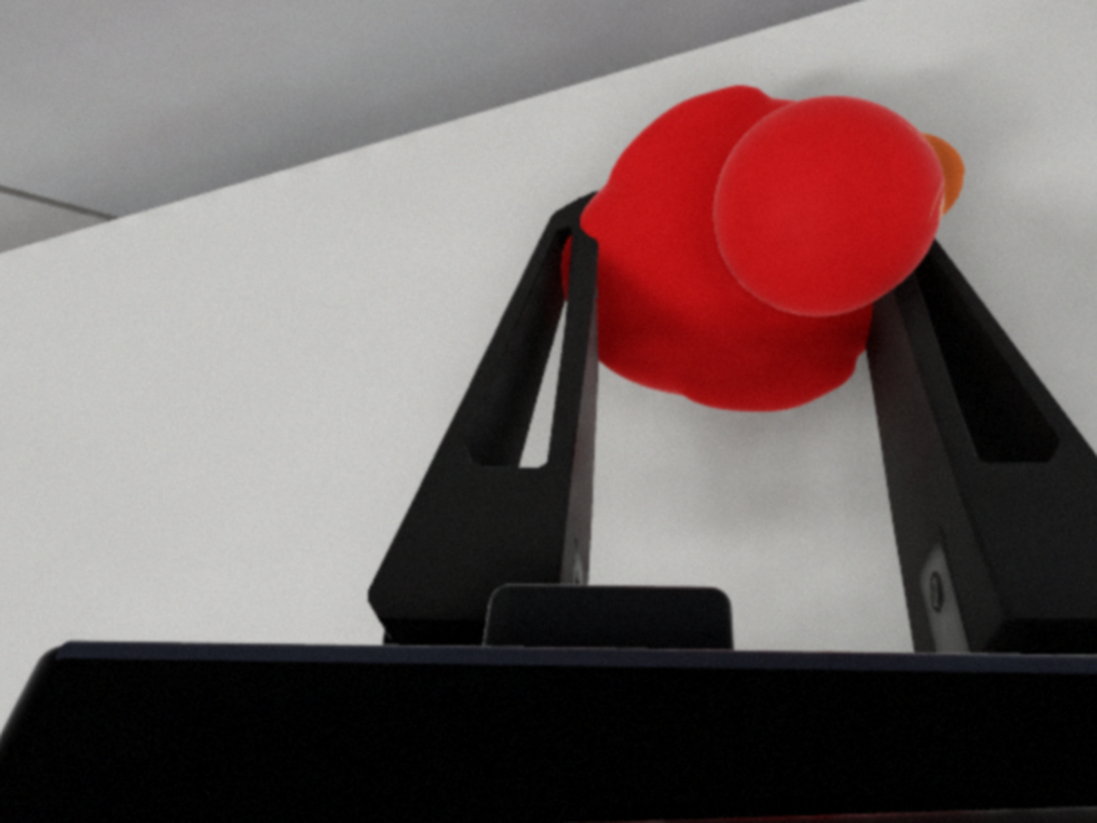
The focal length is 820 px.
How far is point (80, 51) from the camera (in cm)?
11.6
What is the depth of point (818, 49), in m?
0.149
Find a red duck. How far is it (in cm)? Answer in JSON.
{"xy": [776, 281], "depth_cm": 9.5}
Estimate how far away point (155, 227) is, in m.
0.157
